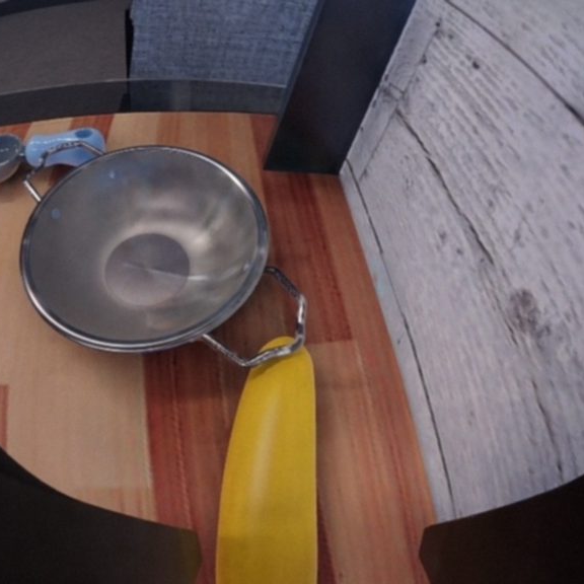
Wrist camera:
Going 1 inch along the direction the fingers point: short of point (22,306) still? True or false?
True
right shift needed to reach the silver metal bowl? True or false?
False
what's the side-to-side gap from the fingers to point (152,139)
I need it in inches. No need to be exact.
left: 3
Relative to the hand, does point (22,306) fall on the left or right?
left
How far does the hand need to go straight ahead to be even with point (317,233) in inches? No need to be exact. Digits only.
4
Up or down in my own frame, to aim at the silver metal bowl?
up
Along the approach direction, how far is point (152,139) past the fingertips in inches? No need to be exact. Digits only.
5
